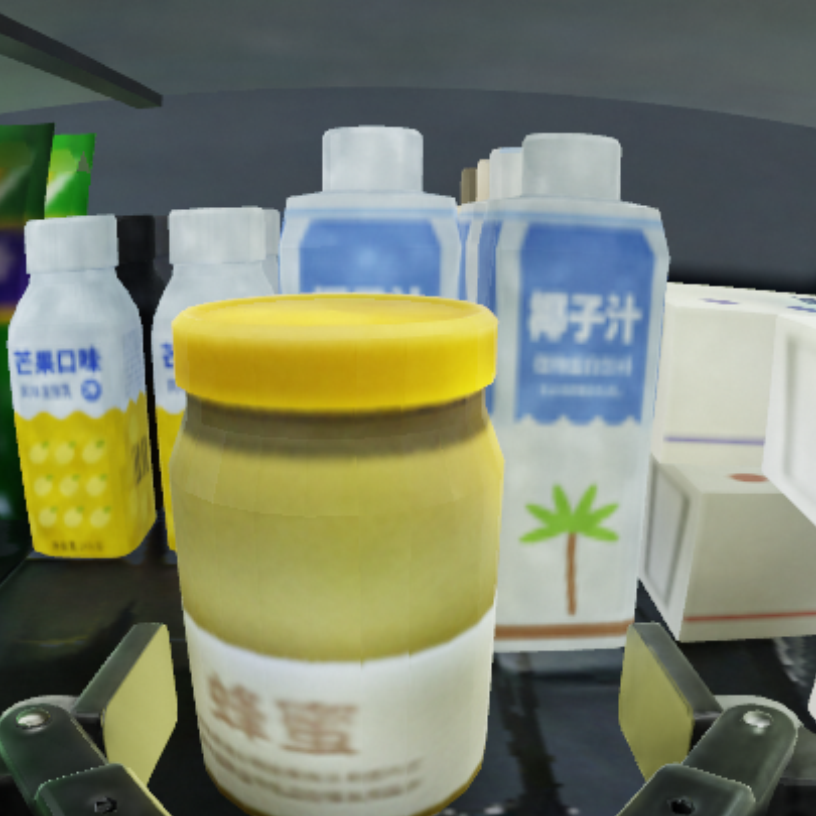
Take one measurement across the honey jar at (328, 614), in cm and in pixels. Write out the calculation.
Real size ≈ 6.3 cm
Edges: (183, 616), (495, 612)
Apparent size = √((495 − 183)² + (616 − 612)²) = 312 px
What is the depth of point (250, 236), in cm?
27.1
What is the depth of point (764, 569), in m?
0.228
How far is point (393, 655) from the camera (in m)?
0.140
